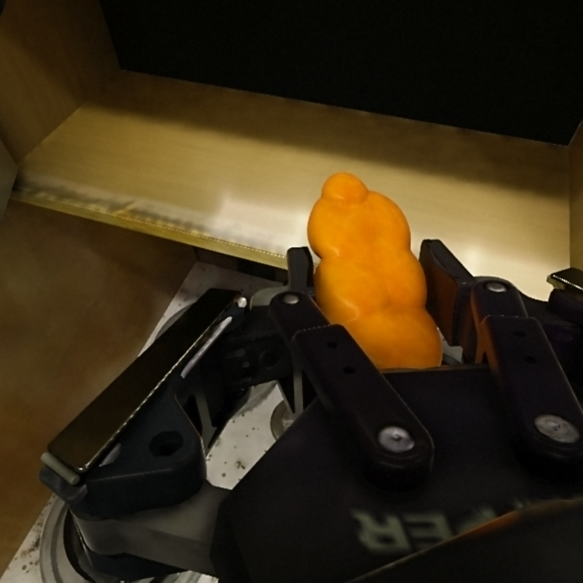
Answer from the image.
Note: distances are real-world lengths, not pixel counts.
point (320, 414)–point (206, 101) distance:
272 mm
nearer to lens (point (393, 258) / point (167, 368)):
point (167, 368)
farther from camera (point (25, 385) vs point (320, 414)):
point (25, 385)
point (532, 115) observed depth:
264 mm
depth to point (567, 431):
73 mm
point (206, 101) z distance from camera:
307 mm
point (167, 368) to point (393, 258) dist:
91 mm
